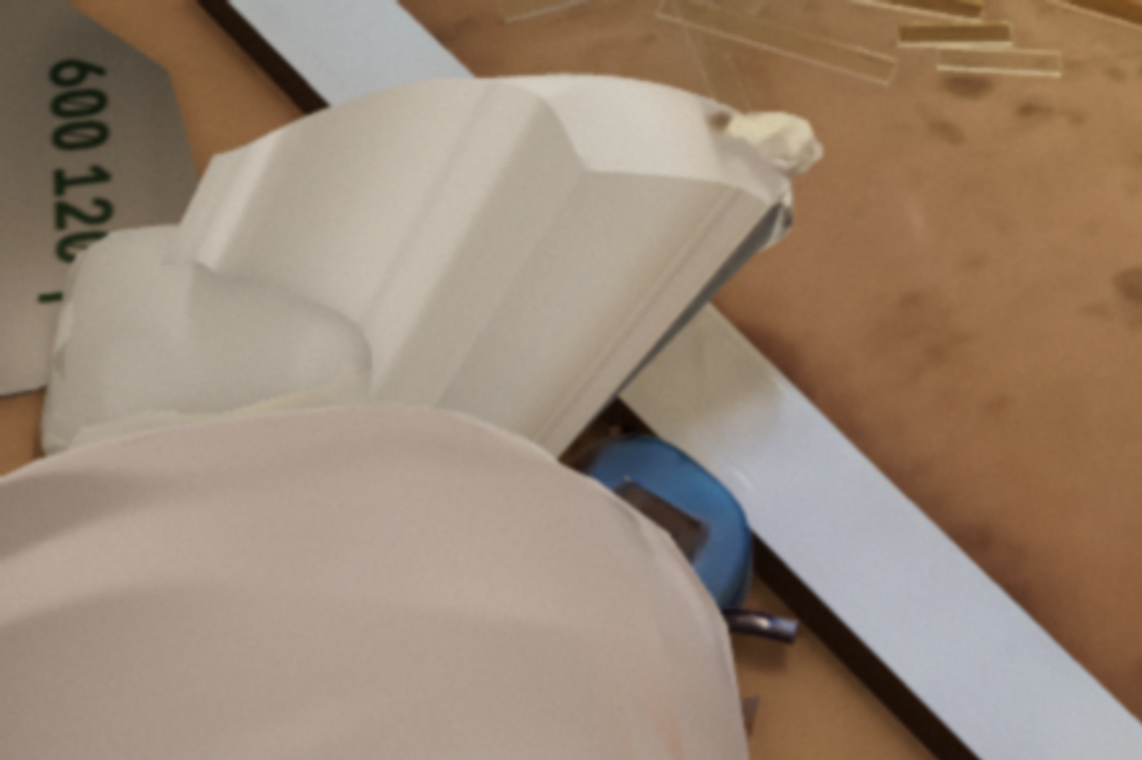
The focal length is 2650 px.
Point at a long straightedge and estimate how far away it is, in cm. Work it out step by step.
Position in the image: (948, 670)
Endpoints: (918, 739), (1032, 621)
Span in the image = √((1032 - 918)² + (739 - 621)²) = 164 px
Actual span ≈ 5.2 cm
Depth = focal length × actual span / span in the image = 2650 × 5.2 / 164 = 84.0 cm
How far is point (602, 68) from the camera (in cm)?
100.5
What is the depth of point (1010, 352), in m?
0.931
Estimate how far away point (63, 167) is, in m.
0.962
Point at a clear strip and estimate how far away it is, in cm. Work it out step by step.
Position in the image: (771, 40)
Endpoints: (713, 18), (893, 72)
Span in the image = √((893 - 713)² + (72 - 18)²) = 188 px
Actual span ≈ 7.4 cm
Depth = focal length × actual span / span in the image = 2650 × 7.4 / 188 = 104.3 cm
